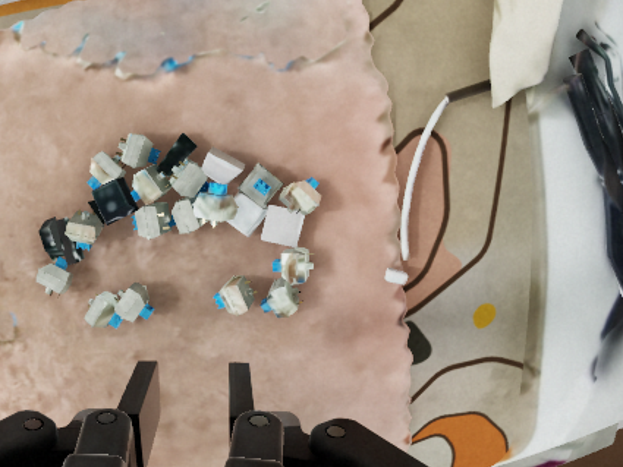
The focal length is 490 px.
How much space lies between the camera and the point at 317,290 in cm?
23.2

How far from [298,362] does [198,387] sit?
0.051m

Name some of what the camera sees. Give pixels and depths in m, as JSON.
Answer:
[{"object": "white keycap", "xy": [225, 172], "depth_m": 0.202}, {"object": "coiled black cable", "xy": [610, 199], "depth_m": 0.246}]

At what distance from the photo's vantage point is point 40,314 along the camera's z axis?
21.1 centimetres

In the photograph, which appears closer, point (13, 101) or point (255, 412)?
point (255, 412)

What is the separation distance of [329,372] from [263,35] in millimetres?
165

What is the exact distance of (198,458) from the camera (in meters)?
0.236

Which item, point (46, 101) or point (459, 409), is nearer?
point (46, 101)

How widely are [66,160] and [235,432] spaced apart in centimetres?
15.8

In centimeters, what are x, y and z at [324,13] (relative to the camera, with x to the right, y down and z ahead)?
(0.9, -10.2, 21.3)

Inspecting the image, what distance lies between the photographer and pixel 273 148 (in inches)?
8.59

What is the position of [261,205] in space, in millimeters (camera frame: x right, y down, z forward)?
(-22, -12, 214)

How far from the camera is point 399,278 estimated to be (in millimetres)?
230

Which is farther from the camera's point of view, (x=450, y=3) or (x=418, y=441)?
(x=418, y=441)

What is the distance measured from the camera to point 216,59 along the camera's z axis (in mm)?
208

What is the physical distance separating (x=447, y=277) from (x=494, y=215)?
4.1 cm

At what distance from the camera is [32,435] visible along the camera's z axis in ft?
0.304

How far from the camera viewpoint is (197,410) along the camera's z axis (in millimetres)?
232
